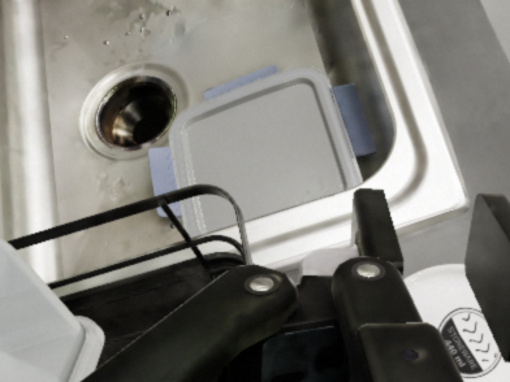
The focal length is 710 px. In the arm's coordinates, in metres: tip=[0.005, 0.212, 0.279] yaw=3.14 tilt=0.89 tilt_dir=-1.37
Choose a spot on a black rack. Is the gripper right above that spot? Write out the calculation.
Black rack: pixel (102, 216)
Going straight down, the gripper lands at: (444, 378)
Error right in the picture ~ -0.176 m
Error up in the picture ~ 0.083 m
Picture right, in the arm's axes = (cos(yaw), sin(yaw)) = (cos(3.14), sin(3.14)) = (-1.000, 0.002)
Picture up, in the arm's axes = (-sin(yaw), cos(yaw)) = (-0.002, -1.000)
Move = error right * picture right + error up * picture up = -0.176 * (-1.000, 0.002) + 0.083 * (-0.002, -1.000) = (0.176, -0.083) m
Target = tip + move = (0.005, 0.212) + (0.176, -0.083) = (0.181, 0.129) m
Distance to move = sqrt(0.176**2 + (-0.083)**2) = 0.195 m
Lined up (within 0.02 m)? 0.195 >= 0.02, so no
